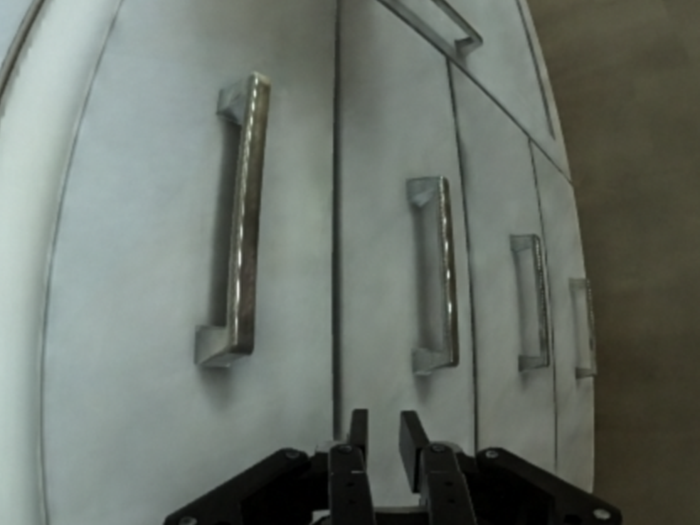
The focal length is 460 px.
Input: Let me know the depth of point column 56, row 44. Round it. Reply in plain English.
Output: 19 centimeters.
Input: Judge whether the drawer at column 576, row 468 lies more than 110 centimeters away from the camera.
Output: No
Input: Find the depth of point column 241, row 451. Round it. Reply in plain English.
Output: 20 centimeters.
Input: Estimate the distance between the camera and point column 73, row 497. Round it. Reply in plain English.
Output: Roughly 14 centimeters from the viewpoint.
Input: Estimate how far from the lens point column 663, row 182 is. Round it. Reply in plain English.
Output: Maybe 73 centimeters.
Input: Tell me how far into the scene point column 695, row 212 sits, measured from the camera. Round it. Reply in plain English.
Output: Close to 68 centimeters.
Input: What's the depth to point column 108, row 169? Round it. Reply in plain English.
Output: 18 centimeters or so.
